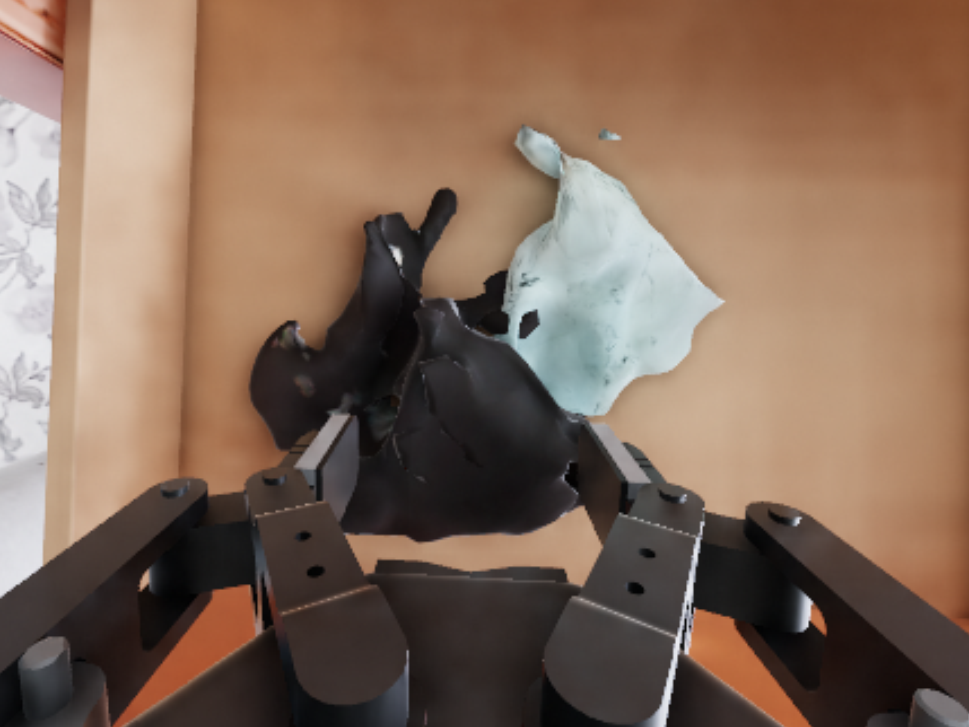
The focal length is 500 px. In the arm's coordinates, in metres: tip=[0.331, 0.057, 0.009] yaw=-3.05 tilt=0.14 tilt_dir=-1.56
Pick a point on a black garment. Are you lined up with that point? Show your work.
Black garment: at (452, 452)
Going straight down, the gripper lands at: (465, 429)
Offset right in the picture ≈ -0.005 m
Offset up in the picture ≈ -0.009 m
Picture right, in the arm's axes = (cos(yaw), sin(yaw)) = (cos(-3.05), sin(-3.05)) = (-0.996, -0.091)
Picture up, in the arm's axes = (-sin(yaw), cos(yaw)) = (0.091, -0.996)
Move = offset right × picture right + offset up × picture up = -0.005 × (-0.996, -0.091) + (-0.009) × (0.091, -0.996) = (0.004, 0.009) m
Goal = tip + move = (0.331, 0.057) + (0.004, 0.009) = (0.335, 0.066) m
Length of the move = √(0.004² + 0.009²) = 0.010 m
Lined up (within 0.02 m)? 0.010 < 0.02, so yes
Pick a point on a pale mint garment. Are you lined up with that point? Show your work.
Pale mint garment: at (608, 323)
Going straight down, the gripper lands at: (465, 429)
Offset right in the picture ≈ 0.055 m
Offset up in the picture ≈ 0.037 m
Picture right, in the arm's axes = (cos(yaw), sin(yaw)) = (cos(-3.05), sin(-3.05)) = (-0.996, -0.091)
Picture up, in the arm's axes = (-sin(yaw), cos(yaw)) = (0.091, -0.996)
Move = offset right × picture right + offset up × picture up = 0.055 × (-0.996, -0.091) + 0.037 × (0.091, -0.996) = (-0.051, -0.042) m
Goal = tip + move = (0.331, 0.057) + (-0.051, -0.042) = (0.280, 0.015) m
Length of the move = √((-0.051)² + (-0.042)²) = 0.066 m
Lined up (within 0.02 m)? 0.066 ≥ 0.02, so no
